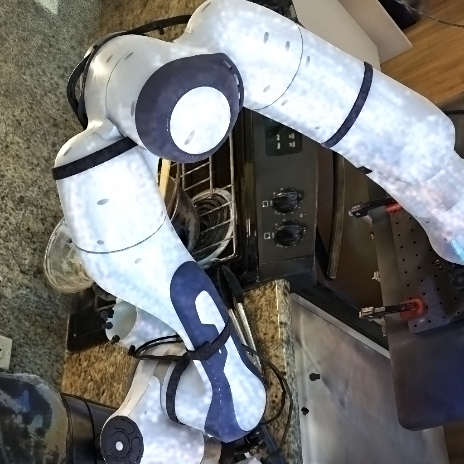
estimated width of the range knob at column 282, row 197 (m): 0.05
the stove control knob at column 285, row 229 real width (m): 0.05
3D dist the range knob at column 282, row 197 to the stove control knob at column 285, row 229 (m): 0.08
